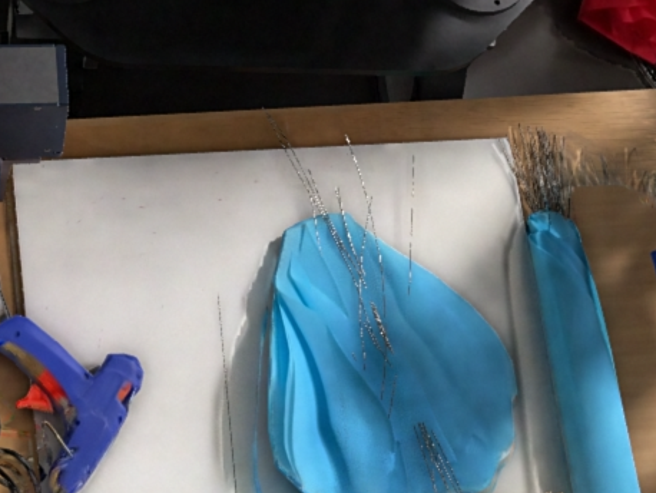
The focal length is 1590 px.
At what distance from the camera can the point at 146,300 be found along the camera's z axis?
3.888 ft

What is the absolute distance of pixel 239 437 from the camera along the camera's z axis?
1.168m

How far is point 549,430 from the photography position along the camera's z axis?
1.226 metres

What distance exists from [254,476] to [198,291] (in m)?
0.144

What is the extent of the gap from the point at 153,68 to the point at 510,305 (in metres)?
0.335

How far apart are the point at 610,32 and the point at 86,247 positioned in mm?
675

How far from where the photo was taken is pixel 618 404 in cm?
121.4

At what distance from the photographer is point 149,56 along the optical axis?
1241mm

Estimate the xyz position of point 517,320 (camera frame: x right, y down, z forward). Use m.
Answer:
(0.146, 0.057, 1.249)

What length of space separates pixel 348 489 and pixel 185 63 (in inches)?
13.94

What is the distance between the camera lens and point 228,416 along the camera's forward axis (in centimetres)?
117.2

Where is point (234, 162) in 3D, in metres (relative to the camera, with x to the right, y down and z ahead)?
(-0.073, -0.065, 1.237)

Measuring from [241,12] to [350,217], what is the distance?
0.190 m

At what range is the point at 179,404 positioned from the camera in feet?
3.824

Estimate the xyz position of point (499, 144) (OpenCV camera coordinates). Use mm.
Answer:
(137, -83, 1295)

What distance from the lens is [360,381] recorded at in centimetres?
118.1

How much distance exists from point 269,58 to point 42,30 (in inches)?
8.02

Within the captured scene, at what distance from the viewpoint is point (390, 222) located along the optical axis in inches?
49.25
